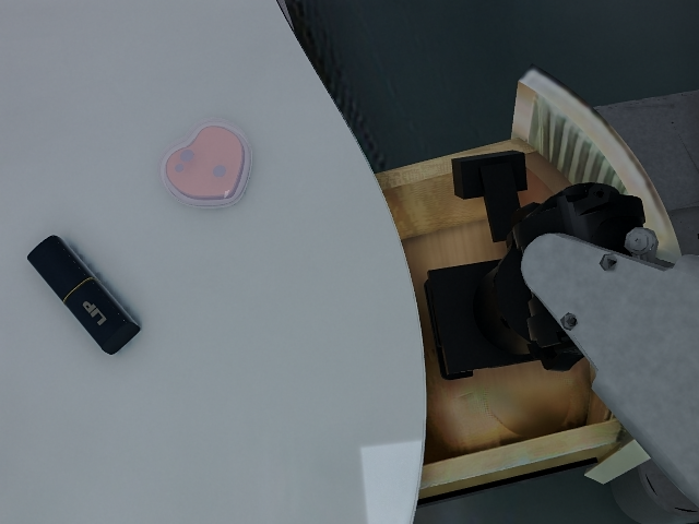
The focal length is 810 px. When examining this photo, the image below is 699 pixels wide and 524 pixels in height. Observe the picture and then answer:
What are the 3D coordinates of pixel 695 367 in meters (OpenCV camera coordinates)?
(0.133, 0.041, 0.310)

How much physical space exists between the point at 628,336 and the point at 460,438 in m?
0.32

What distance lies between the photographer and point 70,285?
430mm

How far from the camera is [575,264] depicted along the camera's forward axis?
0.34 meters

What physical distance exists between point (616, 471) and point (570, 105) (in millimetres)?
261

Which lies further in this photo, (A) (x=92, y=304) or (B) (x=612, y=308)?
(A) (x=92, y=304)

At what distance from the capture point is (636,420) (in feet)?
1.06

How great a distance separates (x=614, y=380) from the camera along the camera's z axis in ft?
1.08

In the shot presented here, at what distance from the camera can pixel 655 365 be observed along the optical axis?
1.046ft

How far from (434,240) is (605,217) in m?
0.33

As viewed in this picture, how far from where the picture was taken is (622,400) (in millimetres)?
326

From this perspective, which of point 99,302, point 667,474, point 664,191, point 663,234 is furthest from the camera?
point 664,191

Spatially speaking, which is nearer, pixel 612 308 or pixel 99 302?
pixel 612 308

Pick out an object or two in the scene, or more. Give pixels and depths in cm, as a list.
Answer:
- dark lipstick tube (59,276): 43.3 cm
- pink heart-shaped container (196,170): 44.9 cm

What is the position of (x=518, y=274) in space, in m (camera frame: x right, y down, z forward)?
(0.092, 0.007, 0.437)

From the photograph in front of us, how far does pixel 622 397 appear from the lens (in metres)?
0.33

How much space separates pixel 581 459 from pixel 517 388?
0.08 m

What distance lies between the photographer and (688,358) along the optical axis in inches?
12.26
